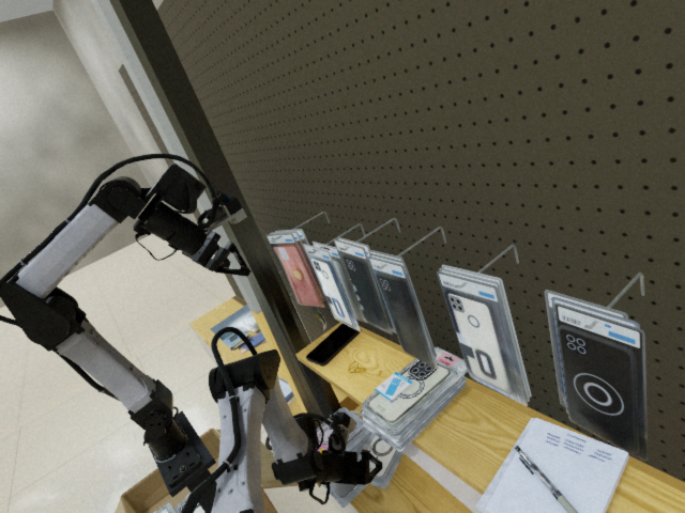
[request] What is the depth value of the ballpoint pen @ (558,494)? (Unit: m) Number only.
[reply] 0.568
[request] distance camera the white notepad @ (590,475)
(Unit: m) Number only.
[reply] 0.585
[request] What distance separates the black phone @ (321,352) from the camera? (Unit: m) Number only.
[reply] 1.063
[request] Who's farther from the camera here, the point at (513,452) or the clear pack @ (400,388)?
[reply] clear pack @ (400,388)
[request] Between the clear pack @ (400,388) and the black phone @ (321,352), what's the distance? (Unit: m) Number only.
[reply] 0.314
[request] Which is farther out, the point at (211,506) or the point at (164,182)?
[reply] point at (211,506)
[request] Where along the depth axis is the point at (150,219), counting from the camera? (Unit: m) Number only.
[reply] 0.746
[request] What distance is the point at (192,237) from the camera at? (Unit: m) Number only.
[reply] 0.791
